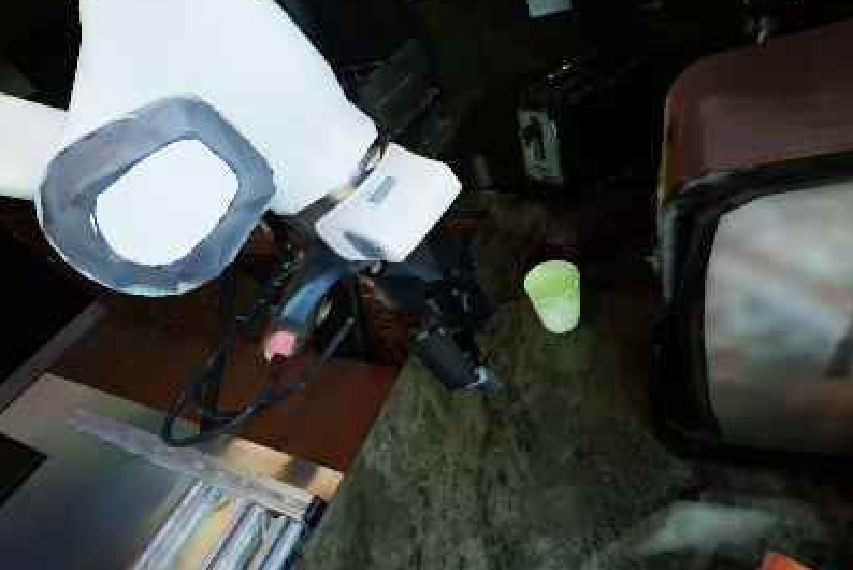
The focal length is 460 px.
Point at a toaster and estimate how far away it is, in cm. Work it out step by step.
Pixel: (613, 104)
Edge pixels: (564, 64), (623, 181)
Apparent span = sqrt((623 - 564)^2 + (181 - 64)^2) = 131 px
Actual span: about 24.0 cm
Depth = focal length * actual span / apparent span = 460 * 24.0 / 131 = 84.3 cm
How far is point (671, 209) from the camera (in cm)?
30.2
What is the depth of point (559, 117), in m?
0.770
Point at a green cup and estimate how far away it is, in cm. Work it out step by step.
Pixel: (559, 302)
Edge pixels: (552, 260), (552, 330)
Apparent span = 330 - 260 = 70 px
Actual span: about 10.1 cm
Depth = focal length * actual span / apparent span = 460 * 10.1 / 70 = 66.4 cm
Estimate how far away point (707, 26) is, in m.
1.144
